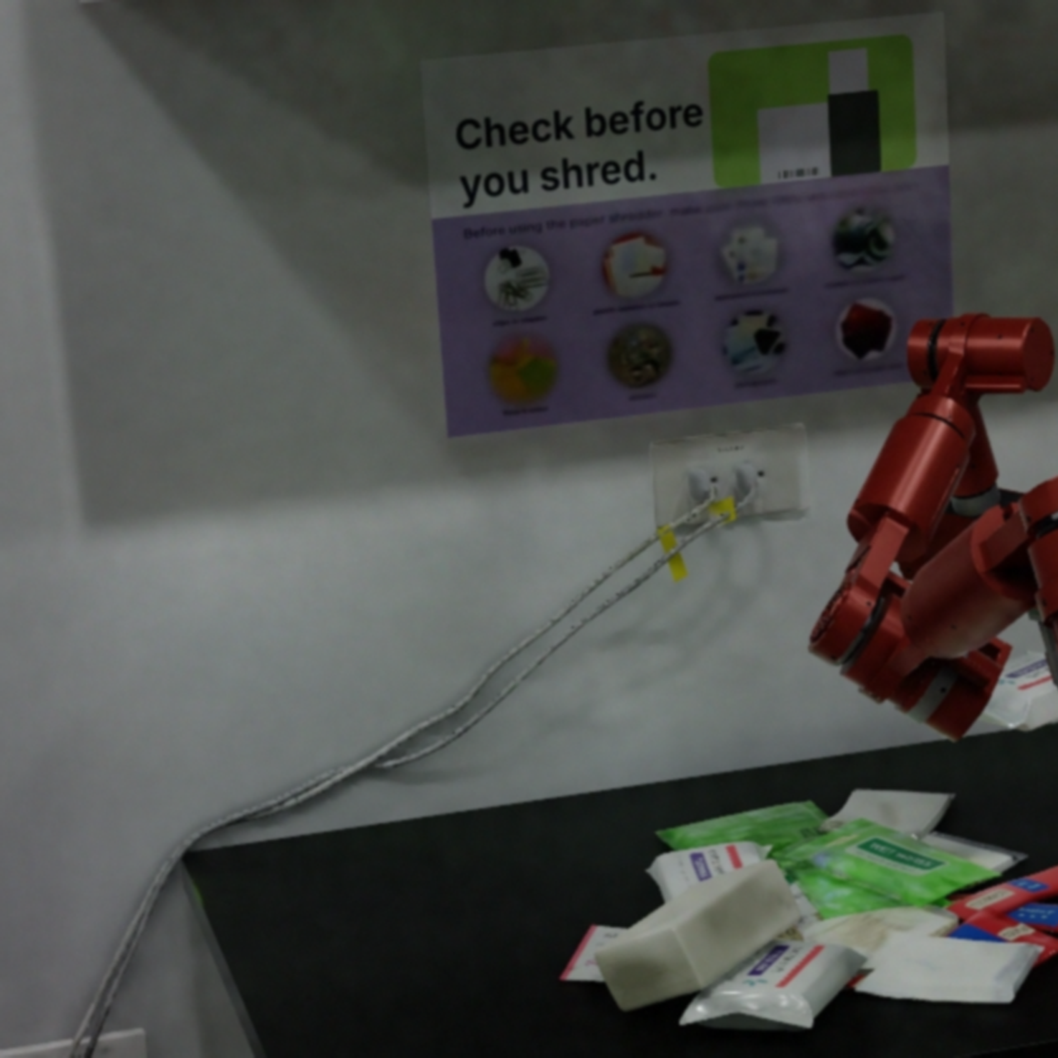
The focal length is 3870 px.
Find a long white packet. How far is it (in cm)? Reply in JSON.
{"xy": [984, 977], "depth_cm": 271.1}
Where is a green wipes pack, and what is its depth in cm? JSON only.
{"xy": [840, 893], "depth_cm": 286.3}
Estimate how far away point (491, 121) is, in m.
2.966
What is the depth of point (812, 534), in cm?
313.9
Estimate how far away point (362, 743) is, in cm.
306.8
